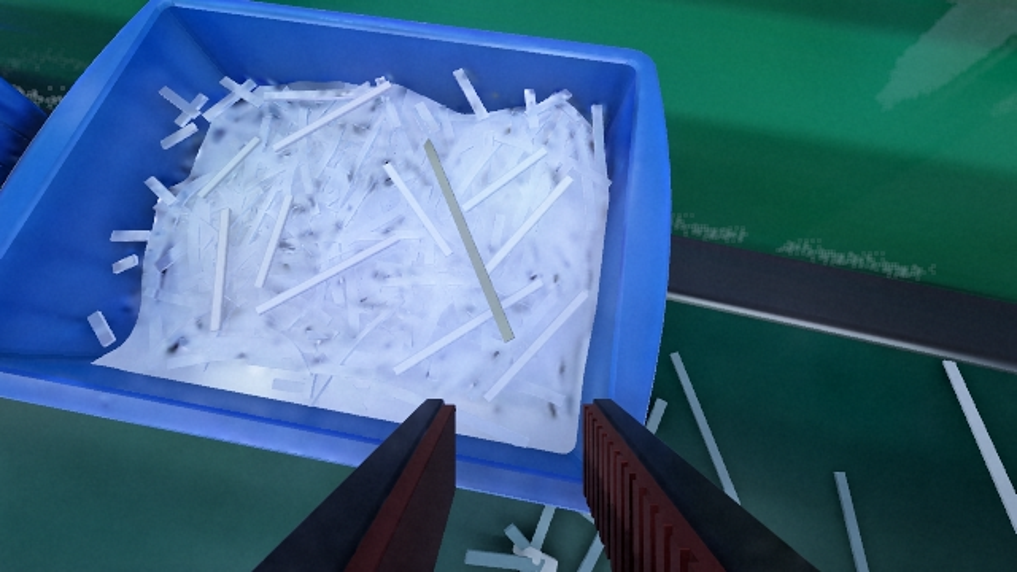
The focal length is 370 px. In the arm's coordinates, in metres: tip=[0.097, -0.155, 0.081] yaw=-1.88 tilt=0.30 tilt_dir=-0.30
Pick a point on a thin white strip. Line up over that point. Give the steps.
Thin white strip: pixel (216, 285)
Going straight down, the gripper lands at: (515, 434)
Offset right in the image ≈ -0.128 m
Offset up in the image ≈ 0.060 m
Image right, in the arm's axes = (cos(yaw), sin(yaw)) = (cos(-1.88), sin(-1.88)) = (-0.304, -0.953)
Image up, in the arm's axes = (-sin(yaw), cos(yaw)) = (0.953, -0.304)
Move = offset right * image right + offset up * image up = -0.128 * (-0.304, -0.953) + 0.060 * (0.953, -0.304) = (0.096, 0.104) m
New position = tip + move = (0.097, -0.155) + (0.096, 0.104) = (0.193, -0.051) m
Length of the move = sqrt(0.096^2 + 0.104^2) = 0.142 m
Lined up already (within 0.02 m)? 0.142 >= 0.02, so no
